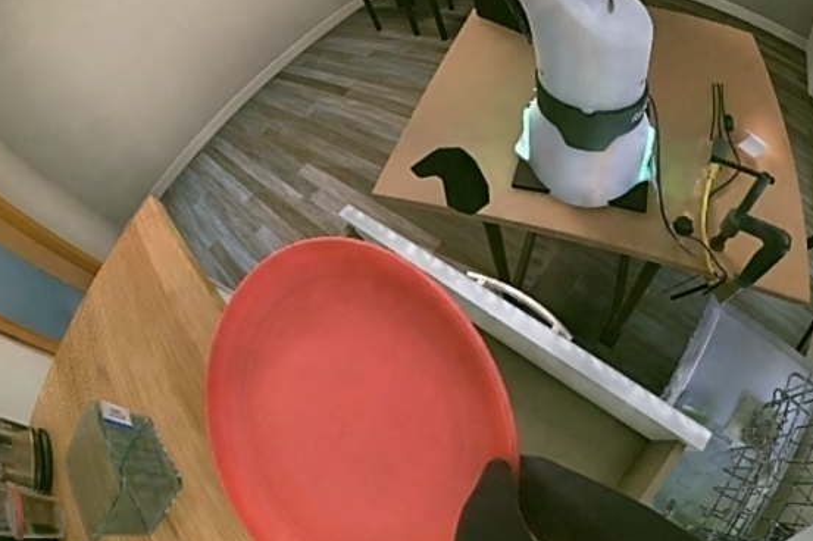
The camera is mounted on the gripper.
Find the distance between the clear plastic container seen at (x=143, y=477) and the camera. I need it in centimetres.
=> ~21.8 centimeters.
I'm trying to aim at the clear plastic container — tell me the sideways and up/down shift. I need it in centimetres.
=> Left 27.3 centimeters and down 8.2 centimeters.
